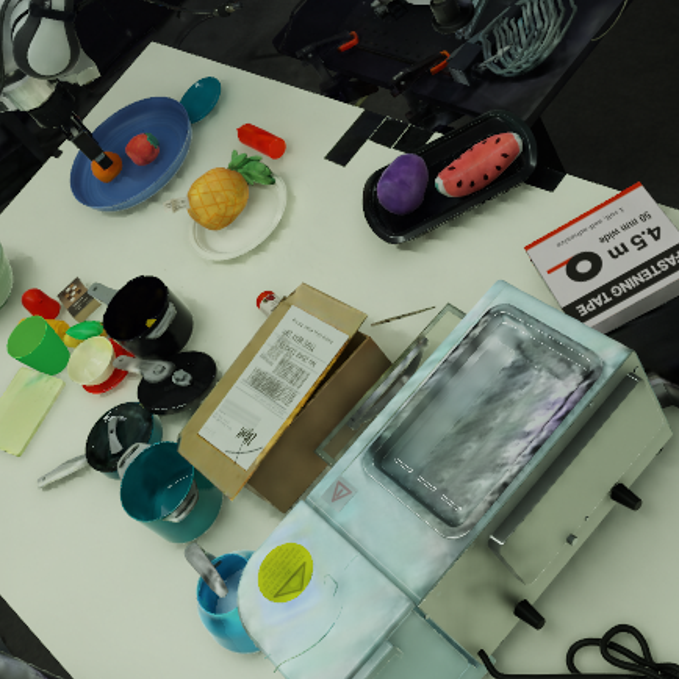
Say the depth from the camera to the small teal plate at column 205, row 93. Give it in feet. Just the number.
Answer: 6.3
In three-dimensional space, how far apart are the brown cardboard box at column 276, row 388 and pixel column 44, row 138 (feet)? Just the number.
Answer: 8.2
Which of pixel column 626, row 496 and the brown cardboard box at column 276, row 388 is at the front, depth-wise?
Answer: pixel column 626, row 496
